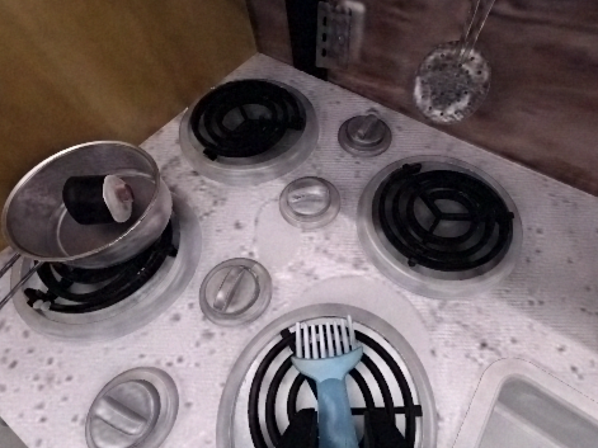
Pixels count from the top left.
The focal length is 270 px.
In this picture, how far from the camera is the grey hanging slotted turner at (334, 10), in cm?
about 21.9 cm
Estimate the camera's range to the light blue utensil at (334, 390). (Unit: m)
about 0.134 m
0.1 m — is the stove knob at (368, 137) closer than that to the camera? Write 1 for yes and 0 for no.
0
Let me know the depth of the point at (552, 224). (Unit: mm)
about 202 mm
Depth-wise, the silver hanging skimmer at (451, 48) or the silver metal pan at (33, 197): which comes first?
the silver hanging skimmer
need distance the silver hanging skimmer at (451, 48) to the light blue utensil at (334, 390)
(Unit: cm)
about 21.6 cm
